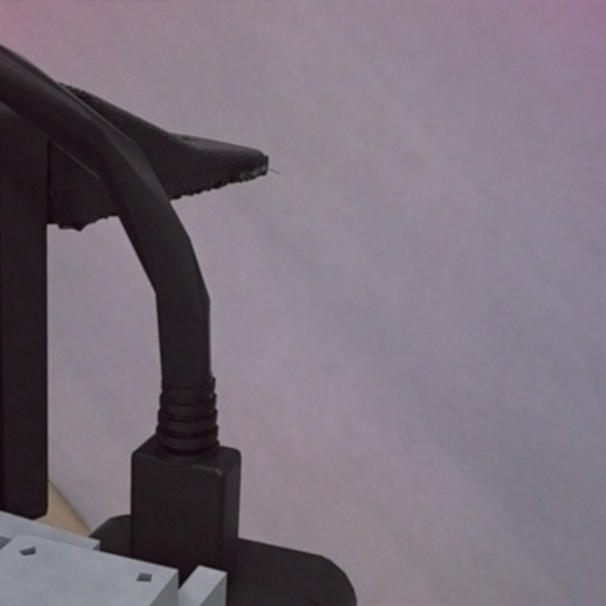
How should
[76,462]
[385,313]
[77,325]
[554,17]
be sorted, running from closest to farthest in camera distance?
[554,17] → [385,313] → [77,325] → [76,462]

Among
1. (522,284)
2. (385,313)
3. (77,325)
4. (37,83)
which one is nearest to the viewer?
(37,83)

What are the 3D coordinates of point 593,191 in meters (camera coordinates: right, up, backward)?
(0.077, 0.030, -0.296)

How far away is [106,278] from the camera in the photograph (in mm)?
485

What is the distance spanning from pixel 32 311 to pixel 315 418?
0.843 ft

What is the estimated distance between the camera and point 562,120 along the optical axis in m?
0.294

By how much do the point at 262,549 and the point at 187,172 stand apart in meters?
0.077

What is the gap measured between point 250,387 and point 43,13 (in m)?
0.169

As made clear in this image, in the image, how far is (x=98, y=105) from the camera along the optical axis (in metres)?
0.172

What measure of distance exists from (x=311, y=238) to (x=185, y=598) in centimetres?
26.1

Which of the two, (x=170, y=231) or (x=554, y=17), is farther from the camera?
(x=554, y=17)

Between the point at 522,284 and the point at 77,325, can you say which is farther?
the point at 77,325

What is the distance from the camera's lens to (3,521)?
139mm

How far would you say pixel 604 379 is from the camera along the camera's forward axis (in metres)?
0.318

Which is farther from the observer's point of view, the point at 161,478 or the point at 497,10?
the point at 497,10

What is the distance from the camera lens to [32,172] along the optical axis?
164mm

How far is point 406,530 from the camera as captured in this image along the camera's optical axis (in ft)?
1.338

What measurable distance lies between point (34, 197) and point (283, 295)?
0.241 meters

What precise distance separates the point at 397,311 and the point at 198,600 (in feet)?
0.805

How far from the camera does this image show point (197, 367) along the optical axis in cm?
13.8

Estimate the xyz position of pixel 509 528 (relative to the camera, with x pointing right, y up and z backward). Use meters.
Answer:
(0.069, -0.075, -0.370)

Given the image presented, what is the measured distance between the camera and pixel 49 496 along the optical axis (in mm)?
596

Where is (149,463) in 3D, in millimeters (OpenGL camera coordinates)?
(-20, -20, -142)
